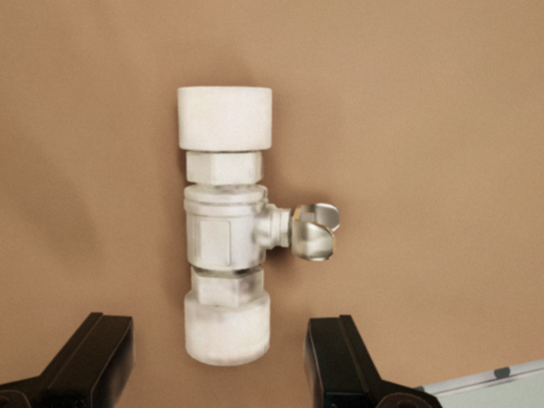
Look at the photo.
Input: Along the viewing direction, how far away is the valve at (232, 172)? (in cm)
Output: The depth is 16.3 cm.
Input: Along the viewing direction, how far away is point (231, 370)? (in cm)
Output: The depth is 20.9 cm.
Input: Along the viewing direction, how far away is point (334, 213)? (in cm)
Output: The depth is 18.9 cm.
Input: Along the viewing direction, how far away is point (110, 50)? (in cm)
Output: The depth is 18.2 cm.
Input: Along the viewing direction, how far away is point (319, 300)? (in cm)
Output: The depth is 20.4 cm.
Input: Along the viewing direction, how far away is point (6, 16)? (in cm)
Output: The depth is 17.9 cm.
